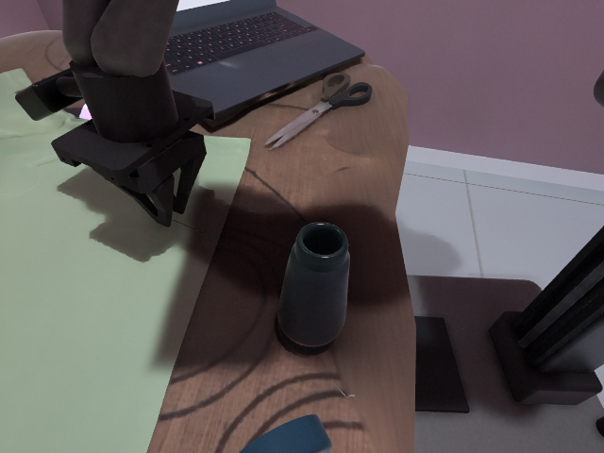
- point (x=96, y=322) observed depth: 11 inches
- further back: the large scissors at (x=336, y=101) or the dark tapered hollow cylinder at (x=321, y=261): the large scissors
- the large scissors at (x=336, y=101) / the dark tapered hollow cylinder at (x=321, y=261) distance: 14 inches
- depth to point (x=75, y=220): 13 inches
- point (x=586, y=359) observed depth: 24 inches
